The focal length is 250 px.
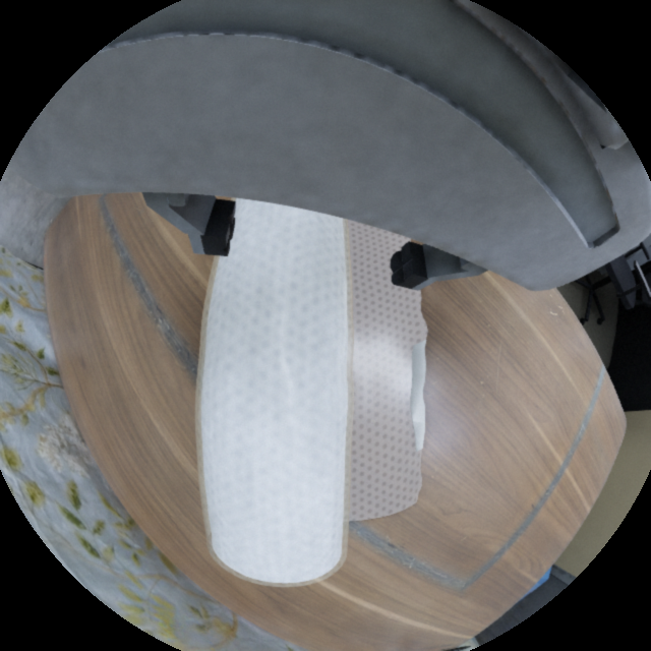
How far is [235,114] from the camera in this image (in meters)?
0.027

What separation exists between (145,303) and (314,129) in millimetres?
354

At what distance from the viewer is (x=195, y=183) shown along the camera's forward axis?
4.1 centimetres

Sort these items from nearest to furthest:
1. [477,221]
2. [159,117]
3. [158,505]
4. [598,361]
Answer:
1. [159,117]
2. [477,221]
3. [158,505]
4. [598,361]

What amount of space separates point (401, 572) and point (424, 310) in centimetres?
34.3

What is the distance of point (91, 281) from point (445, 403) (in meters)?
0.588

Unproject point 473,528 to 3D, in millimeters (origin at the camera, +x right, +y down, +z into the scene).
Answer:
(193, 265, 200)

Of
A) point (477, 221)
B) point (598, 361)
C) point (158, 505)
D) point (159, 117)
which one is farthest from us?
point (598, 361)

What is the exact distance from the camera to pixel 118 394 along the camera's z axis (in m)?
0.249

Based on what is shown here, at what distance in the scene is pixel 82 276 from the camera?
300 mm

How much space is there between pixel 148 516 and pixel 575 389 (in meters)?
0.674

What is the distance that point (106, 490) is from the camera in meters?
0.197

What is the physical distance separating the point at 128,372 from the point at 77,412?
16.2 centimetres

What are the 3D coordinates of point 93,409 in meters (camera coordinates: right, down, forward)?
(-0.359, 0.130, 0.241)

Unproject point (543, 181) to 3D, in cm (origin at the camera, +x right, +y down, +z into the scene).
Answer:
(5.0, -3.3, 3.3)

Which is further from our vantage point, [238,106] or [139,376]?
[139,376]

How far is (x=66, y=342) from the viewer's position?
26.8 centimetres

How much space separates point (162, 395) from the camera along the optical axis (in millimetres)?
250

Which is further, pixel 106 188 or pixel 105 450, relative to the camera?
pixel 105 450

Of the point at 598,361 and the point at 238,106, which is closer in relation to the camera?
the point at 238,106

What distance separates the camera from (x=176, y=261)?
0.295 meters

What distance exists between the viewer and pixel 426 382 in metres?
0.252

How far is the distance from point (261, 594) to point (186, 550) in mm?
119
